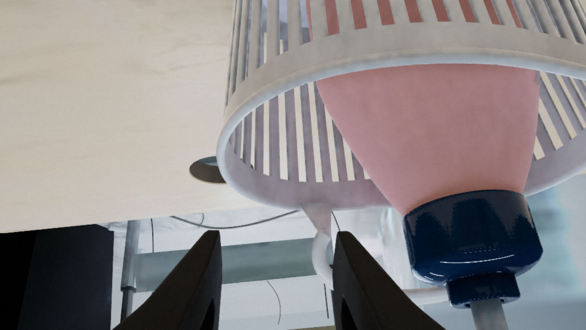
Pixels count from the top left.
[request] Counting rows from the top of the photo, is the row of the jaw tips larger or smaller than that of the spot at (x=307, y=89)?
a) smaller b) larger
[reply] b
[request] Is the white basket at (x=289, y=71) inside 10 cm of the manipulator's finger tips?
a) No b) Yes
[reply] b
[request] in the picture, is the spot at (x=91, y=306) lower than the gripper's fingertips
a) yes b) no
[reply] a
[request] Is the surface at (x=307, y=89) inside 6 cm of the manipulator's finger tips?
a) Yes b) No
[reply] b
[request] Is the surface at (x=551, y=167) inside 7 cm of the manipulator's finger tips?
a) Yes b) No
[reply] b
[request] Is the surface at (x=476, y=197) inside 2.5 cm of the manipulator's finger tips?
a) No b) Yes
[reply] a
